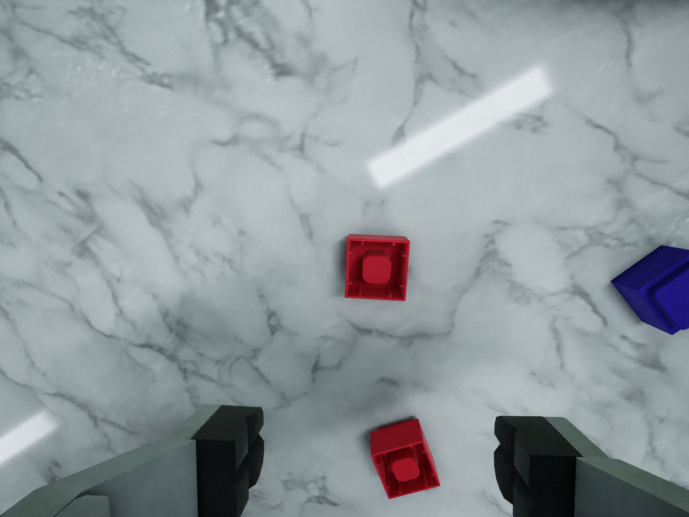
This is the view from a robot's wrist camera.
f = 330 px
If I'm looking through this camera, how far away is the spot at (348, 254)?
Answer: I'd say 16.8 cm.
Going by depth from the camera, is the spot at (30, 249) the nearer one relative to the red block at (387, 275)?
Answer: Nope
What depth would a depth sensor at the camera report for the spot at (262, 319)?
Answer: 20.3 cm.
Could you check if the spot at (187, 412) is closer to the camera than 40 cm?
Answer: Yep
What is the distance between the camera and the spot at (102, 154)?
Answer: I'd say 19.0 cm.
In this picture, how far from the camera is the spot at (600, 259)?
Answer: The spot at (600, 259) sits about 18.4 cm away.
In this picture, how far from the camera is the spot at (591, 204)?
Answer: The camera is 17.8 cm from the spot at (591, 204).
